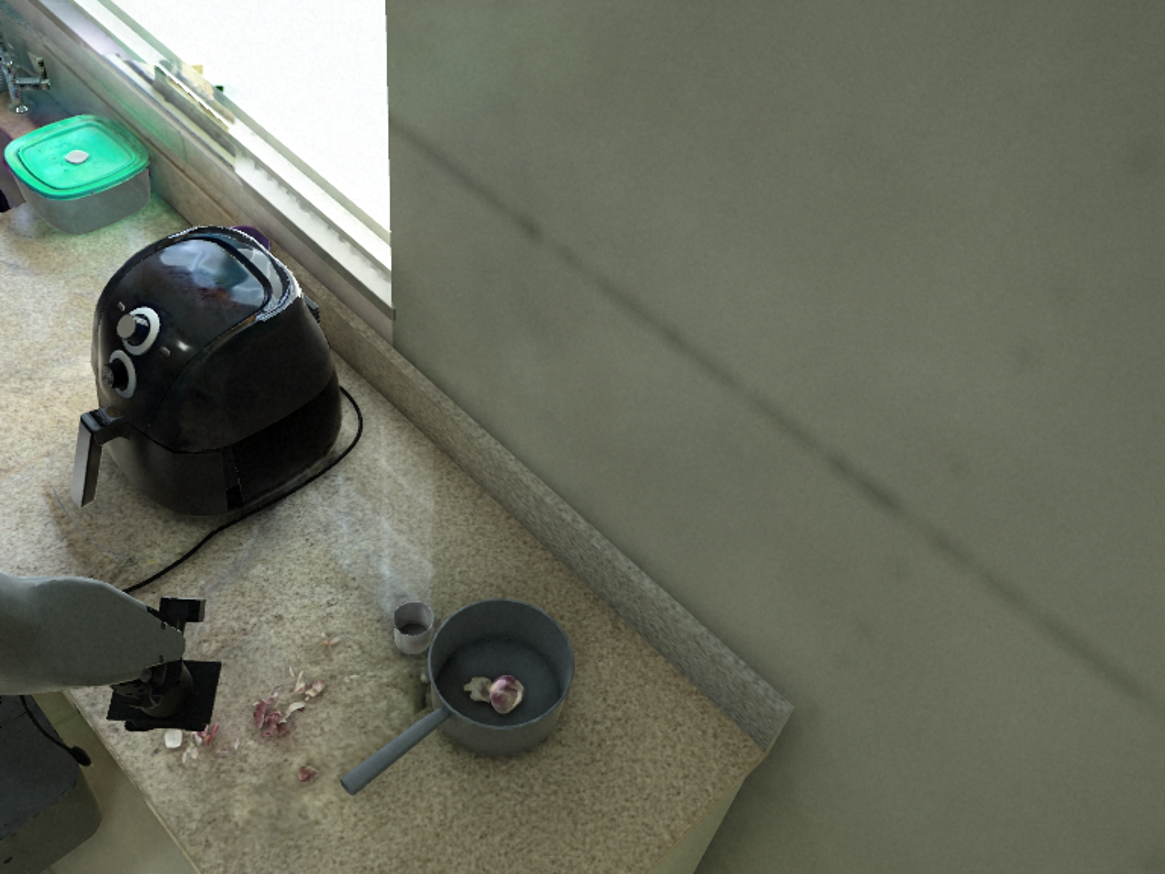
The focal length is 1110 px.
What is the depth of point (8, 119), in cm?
200.7
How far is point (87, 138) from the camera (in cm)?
185.2
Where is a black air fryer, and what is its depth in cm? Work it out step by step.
Pixel: (191, 363)
Opposite edges: (129, 259), (317, 464)
Size in the image = √((317 - 129)² + (464 - 259)²) = 278 px
Actual size ≈ 35.5 cm
Depth = focal length × actual size / size in the image = 1110 × 35.5 / 278 = 141.7 cm
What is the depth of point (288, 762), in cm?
127.3
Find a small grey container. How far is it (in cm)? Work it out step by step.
Pixel: (417, 639)
Opposite edges: (413, 600), (413, 653)
Size in the image = 653 - 600 = 53 px
Actual size ≈ 6.5 cm
Depth = focal length × actual size / size in the image = 1110 × 6.5 / 53 = 136.1 cm
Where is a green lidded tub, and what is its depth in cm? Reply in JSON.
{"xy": [114, 210], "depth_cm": 183.0}
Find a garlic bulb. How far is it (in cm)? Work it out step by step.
Pixel: (496, 691)
Opposite edges: (472, 678), (520, 702)
Size in the image = √((520 - 472)² + (702 - 678)²) = 54 px
Actual size ≈ 6.5 cm
Depth = focal length × actual size / size in the image = 1110 × 6.5 / 54 = 133.6 cm
